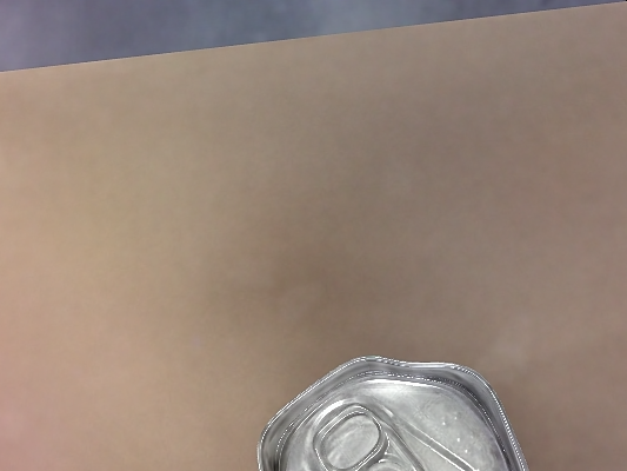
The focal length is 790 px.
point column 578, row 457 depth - 26.4 cm
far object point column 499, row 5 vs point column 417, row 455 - Point column 499, row 5
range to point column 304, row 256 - 29.5 cm
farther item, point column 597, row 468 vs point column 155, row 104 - Point column 155, row 104
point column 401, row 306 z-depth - 28.5 cm
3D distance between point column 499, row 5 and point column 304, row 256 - 112.3 cm
